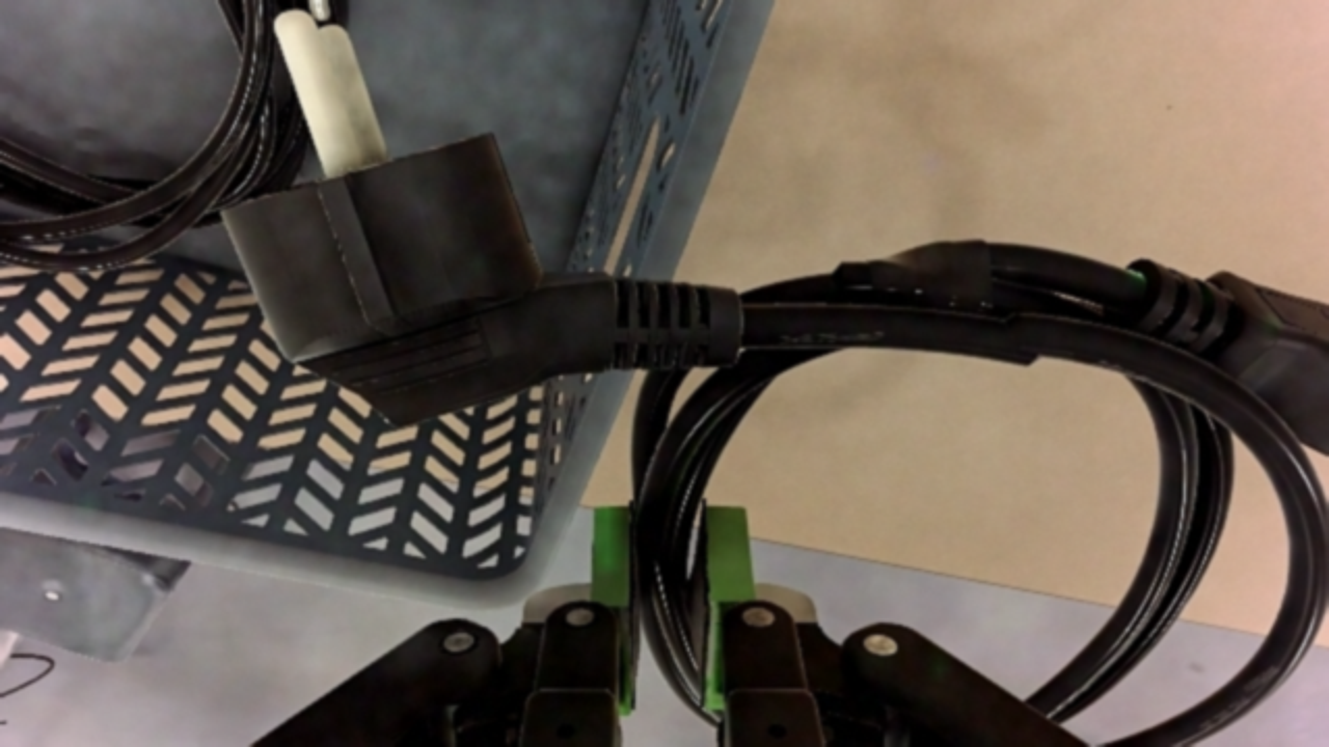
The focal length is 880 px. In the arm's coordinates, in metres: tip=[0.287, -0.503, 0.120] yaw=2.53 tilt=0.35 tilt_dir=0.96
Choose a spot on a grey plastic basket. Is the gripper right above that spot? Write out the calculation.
Grey plastic basket: pixel (601, 395)
Where the gripper would land: (665, 172)
Error right in the picture ≈ -0.016 m
Error up in the picture ≈ 0.002 m
Picture right, in the arm's axes = (cos(yaw), sin(yaw)) = (cos(2.53), sin(2.53)) = (-0.819, 0.574)
Picture up, in the arm's axes = (-sin(yaw), cos(yaw)) = (-0.574, -0.819)
Move = error right × picture right + error up × picture up = -0.016 × (-0.819, 0.574) + 0.002 × (-0.574, -0.819) = (0.012, -0.011) m
New position = tip + move = (0.287, -0.503) + (0.012, -0.011) = (0.299, -0.514) m
Distance to move = √(0.012² + (-0.011)²) = 0.016 m
Lined up (within 0.02 m)? 0.016 < 0.02, so yes
